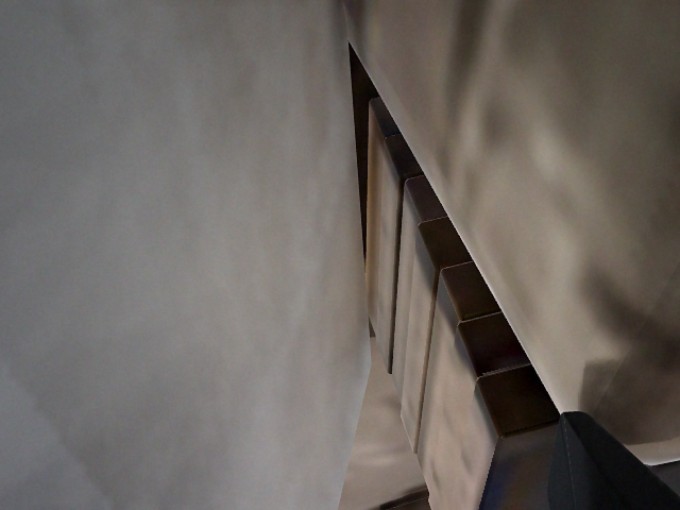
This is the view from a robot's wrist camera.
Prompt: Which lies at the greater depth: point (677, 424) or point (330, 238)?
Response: Point (330, 238)

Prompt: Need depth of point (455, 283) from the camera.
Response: ~17.4cm

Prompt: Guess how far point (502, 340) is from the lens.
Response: ~16.6cm

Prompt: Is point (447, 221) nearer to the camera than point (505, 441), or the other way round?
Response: Point (505, 441)

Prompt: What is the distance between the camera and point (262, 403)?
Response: ~15.5cm

